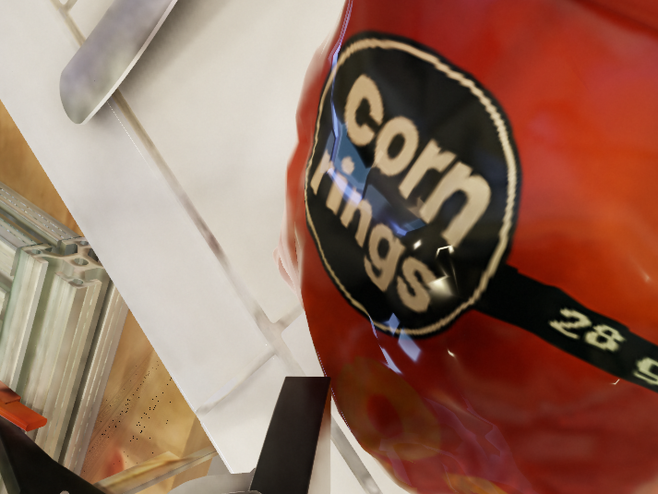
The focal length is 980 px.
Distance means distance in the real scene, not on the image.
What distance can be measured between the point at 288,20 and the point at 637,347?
0.472 ft

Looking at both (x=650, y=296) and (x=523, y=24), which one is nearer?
(x=650, y=296)

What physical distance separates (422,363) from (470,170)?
29mm

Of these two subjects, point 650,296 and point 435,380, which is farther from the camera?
point 435,380

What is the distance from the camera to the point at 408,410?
15.3cm

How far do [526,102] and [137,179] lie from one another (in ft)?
0.535

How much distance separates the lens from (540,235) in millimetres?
129

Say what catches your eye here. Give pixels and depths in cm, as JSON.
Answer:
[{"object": "red snack bag", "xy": [650, 177], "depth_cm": 12.4}]

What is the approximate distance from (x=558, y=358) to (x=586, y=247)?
0.016 meters

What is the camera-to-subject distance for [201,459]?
470mm

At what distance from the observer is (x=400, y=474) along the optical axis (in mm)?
165

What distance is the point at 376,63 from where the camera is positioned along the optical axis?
15.2 cm

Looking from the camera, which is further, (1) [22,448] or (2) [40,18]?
(1) [22,448]

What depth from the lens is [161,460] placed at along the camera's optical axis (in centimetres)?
45.8

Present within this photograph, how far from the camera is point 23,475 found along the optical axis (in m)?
0.414

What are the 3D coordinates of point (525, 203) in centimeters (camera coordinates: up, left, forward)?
(0.6, -2.6, 13.1)

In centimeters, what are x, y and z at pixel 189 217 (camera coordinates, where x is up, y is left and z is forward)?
(0.8, 3.8, 27.0)

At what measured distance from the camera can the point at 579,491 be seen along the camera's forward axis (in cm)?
14.6
